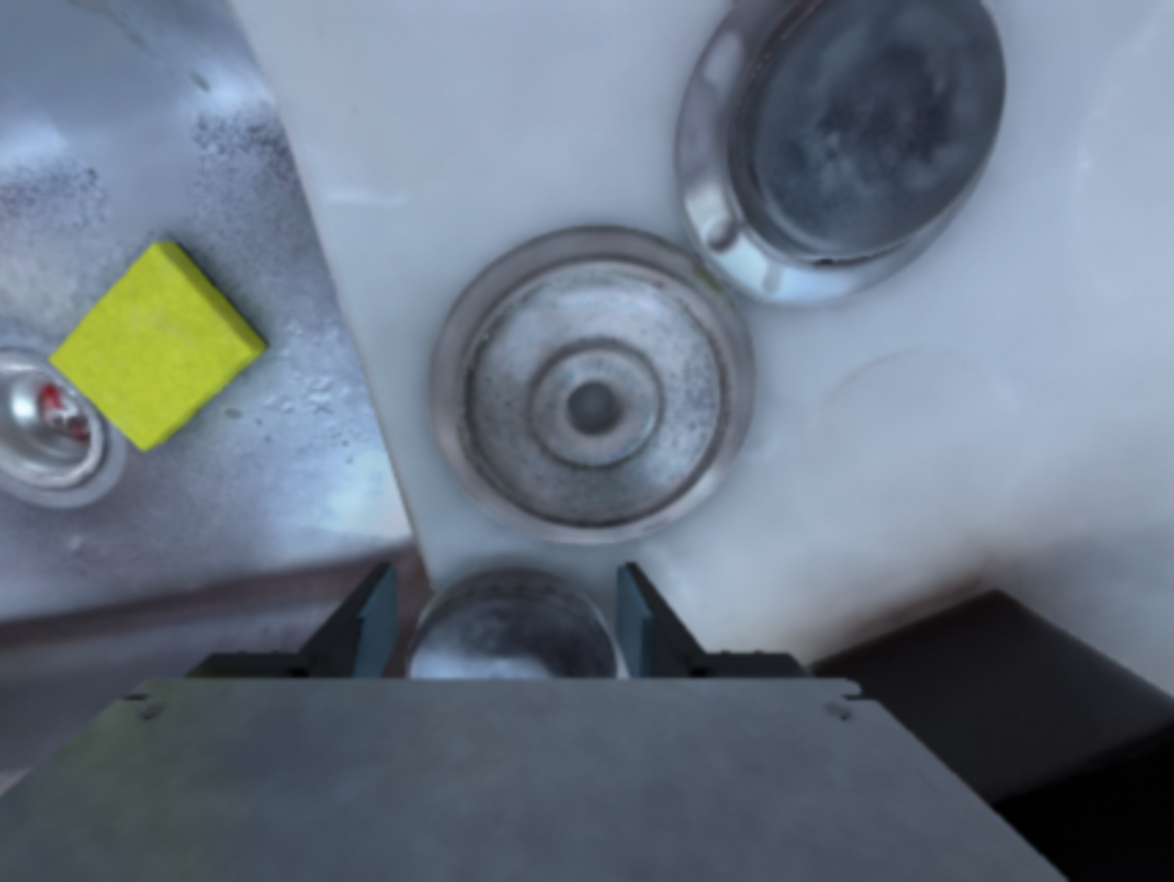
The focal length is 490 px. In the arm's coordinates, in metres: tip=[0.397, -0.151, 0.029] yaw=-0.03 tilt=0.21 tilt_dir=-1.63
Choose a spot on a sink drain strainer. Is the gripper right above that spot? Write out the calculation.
Sink drain strainer: at (50, 442)
Spot straight below the gripper: (508, 584)
Error right in the picture ≈ -0.346 m
Error up in the picture ≈ -0.008 m, after correcting for the viewing angle (in raw pixels, the point is above the landing spot)
Picture right, in the arm's axes = (cos(yaw), sin(yaw)) = (cos(-0.03), sin(-0.03)) = (1.000, -0.030)
Picture up, in the arm's axes = (-sin(yaw), cos(yaw)) = (0.030, 1.000)
Move = error right × picture right + error up × picture up = -0.346 × (1.000, -0.030) + (-0.008) × (0.030, 1.000) = (-0.346, 0.002) m
New position = tip + move = (0.397, -0.151) + (-0.346, 0.002) = (0.051, -0.149) m
Length of the move = √((-0.346)² + 0.002²) = 0.346 m
Lined up (within 0.02 m)? 0.346 ≥ 0.02, so no
